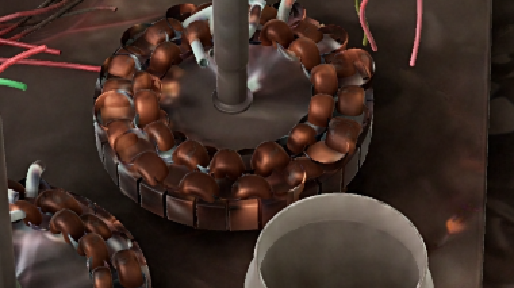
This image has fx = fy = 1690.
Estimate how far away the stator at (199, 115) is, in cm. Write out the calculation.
Real size ≈ 13.5 cm
Edge pixels: (93, 115), (372, 115)
Size in pixels = 372 - 93 = 279 px
Depth = focal length × real size / size in pixels = 1690 × 13.5 / 279 = 81.8 cm
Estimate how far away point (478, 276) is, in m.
0.80
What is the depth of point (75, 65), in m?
0.89
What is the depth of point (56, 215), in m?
0.77
